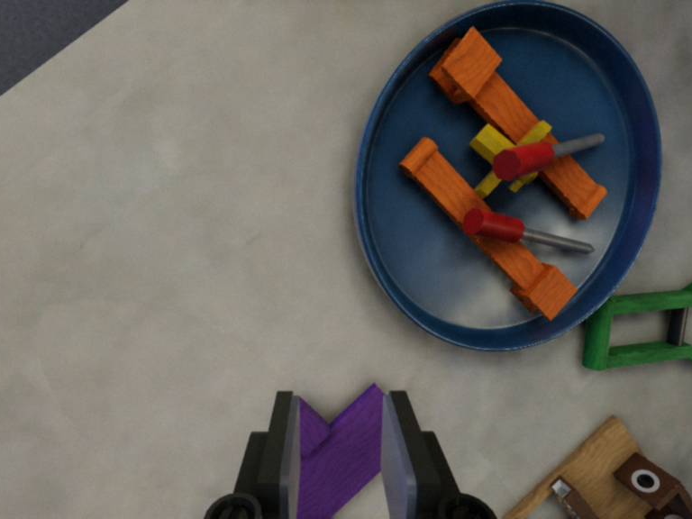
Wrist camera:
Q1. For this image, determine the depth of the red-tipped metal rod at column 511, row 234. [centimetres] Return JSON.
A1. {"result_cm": 26.3}

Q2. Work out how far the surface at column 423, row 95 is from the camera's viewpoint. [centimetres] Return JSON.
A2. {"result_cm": 26.5}

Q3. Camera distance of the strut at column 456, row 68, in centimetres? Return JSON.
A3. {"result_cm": 24.4}

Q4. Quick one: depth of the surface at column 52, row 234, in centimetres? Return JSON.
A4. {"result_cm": 22.9}

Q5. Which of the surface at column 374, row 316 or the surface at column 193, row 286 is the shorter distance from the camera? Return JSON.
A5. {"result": "surface at column 193, row 286"}

